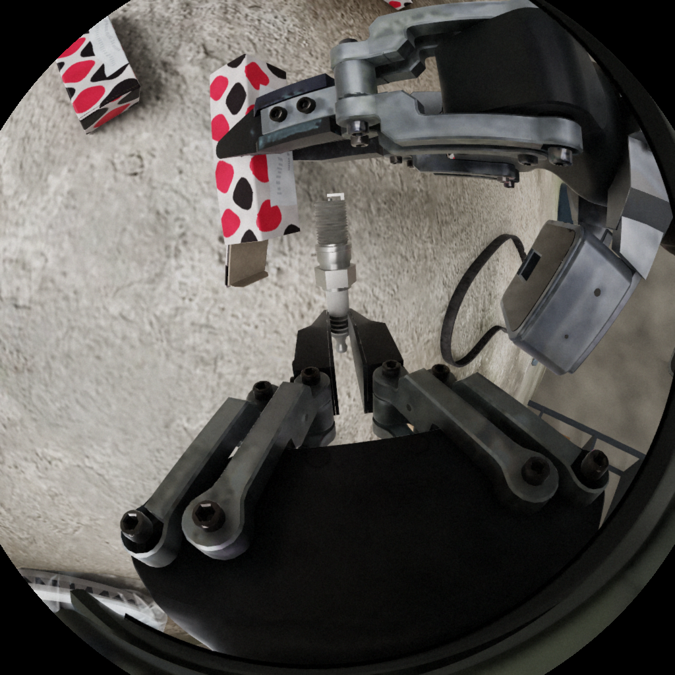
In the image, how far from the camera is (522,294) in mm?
75

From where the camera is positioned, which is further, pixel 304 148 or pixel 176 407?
pixel 176 407

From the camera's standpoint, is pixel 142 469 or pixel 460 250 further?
pixel 460 250

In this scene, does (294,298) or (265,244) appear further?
(294,298)

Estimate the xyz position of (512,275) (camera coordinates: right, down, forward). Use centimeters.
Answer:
(39.8, -14.2, 52.2)

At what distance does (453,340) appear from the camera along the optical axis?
391mm

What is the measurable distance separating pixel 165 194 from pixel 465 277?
361 mm

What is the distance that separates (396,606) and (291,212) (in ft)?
0.44

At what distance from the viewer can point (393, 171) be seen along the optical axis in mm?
213

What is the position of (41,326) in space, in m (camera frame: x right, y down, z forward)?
(-0.165, -0.006, 0.087)

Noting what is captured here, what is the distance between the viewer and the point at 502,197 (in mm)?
386

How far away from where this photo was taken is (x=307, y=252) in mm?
189

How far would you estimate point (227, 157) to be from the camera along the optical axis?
0.290 feet

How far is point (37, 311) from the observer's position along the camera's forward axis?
0.274 feet

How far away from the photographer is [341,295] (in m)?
0.12

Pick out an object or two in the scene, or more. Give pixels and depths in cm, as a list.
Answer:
- black rubber belt (518,244): 47.7 cm
- small red dotted carton (246,179): 9.0 cm
- spark plug (335,243): 10.7 cm

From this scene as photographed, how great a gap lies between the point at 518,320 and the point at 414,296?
22.4 cm

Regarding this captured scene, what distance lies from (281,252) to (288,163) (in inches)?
2.99
